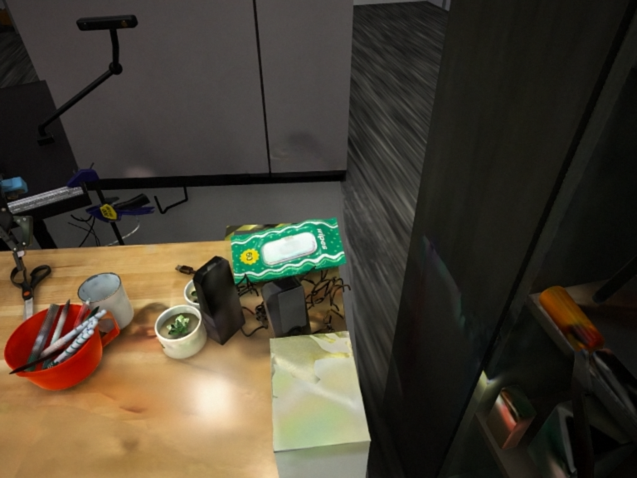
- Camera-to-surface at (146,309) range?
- Around 854 millimetres
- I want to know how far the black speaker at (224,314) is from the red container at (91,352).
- Around 224 millimetres
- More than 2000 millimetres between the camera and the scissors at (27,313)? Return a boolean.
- False
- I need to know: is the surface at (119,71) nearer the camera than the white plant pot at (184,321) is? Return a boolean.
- False
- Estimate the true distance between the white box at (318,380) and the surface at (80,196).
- Around 1031 millimetres
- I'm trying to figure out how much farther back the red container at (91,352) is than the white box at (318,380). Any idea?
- Around 161 millimetres
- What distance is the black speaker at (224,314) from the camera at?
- Around 757 millimetres
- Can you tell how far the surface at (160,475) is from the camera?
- Around 613 millimetres
